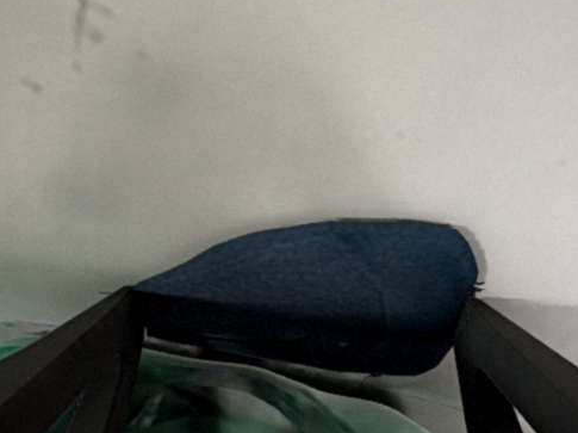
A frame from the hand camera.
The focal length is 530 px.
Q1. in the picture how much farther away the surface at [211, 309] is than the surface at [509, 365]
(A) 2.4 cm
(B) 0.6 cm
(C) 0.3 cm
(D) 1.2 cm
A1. A

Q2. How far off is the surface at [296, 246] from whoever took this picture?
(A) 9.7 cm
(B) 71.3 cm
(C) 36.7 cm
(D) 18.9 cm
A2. A

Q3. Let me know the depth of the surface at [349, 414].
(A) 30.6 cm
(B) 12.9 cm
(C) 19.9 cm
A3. B

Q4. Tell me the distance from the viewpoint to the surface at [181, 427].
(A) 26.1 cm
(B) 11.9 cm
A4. B

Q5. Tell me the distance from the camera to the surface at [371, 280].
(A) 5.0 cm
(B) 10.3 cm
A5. B

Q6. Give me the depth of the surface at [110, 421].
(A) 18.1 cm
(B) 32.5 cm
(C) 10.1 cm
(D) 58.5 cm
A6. C

